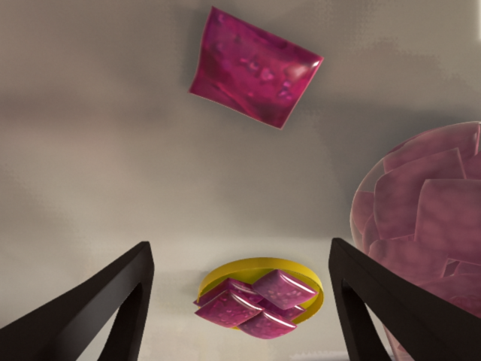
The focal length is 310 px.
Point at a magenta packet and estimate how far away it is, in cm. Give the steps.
Position in the image: (255, 68)
Opposite edges: (199, 48), (301, 95)
Size in the image = sqrt((301 - 199)^2 + (95 - 48)^2) = 112 px
Real size ≈ 5.3 cm
Distance = focal length * real size / size in the image = 310 * 5.3 / 112 = 14.7 cm
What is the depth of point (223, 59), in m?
0.139
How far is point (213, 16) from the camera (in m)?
0.131
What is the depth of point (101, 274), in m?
0.086
